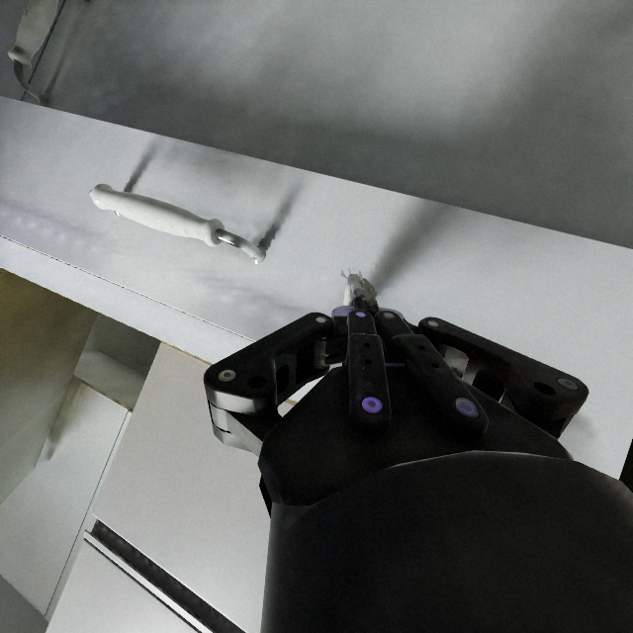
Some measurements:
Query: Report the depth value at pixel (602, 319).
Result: About 15.6 centimetres from the camera.
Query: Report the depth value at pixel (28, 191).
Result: About 25.8 centimetres from the camera.
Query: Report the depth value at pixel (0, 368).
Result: About 55.5 centimetres from the camera.
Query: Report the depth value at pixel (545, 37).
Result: About 21.9 centimetres from the camera.
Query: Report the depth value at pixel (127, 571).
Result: About 38.8 centimetres from the camera.
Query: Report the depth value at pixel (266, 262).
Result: About 20.1 centimetres from the camera.
